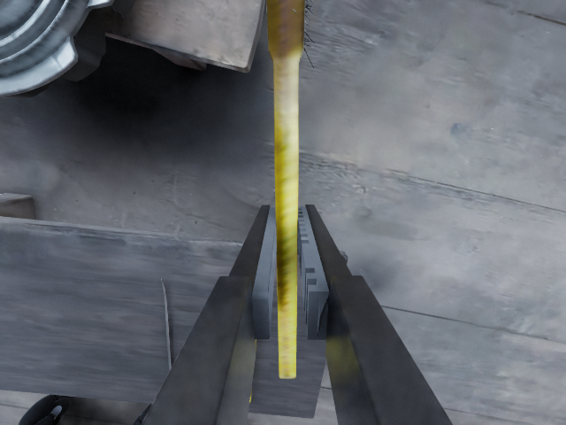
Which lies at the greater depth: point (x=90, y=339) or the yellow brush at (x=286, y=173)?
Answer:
It would be point (x=90, y=339).
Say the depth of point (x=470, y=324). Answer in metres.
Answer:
0.352 metres or so.
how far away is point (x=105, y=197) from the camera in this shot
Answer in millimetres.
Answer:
It's about 299 millimetres away.
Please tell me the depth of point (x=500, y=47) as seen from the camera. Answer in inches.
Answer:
Depth: 9.4 inches.
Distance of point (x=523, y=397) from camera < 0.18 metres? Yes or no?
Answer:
No.
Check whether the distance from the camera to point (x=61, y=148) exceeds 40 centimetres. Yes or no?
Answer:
No.
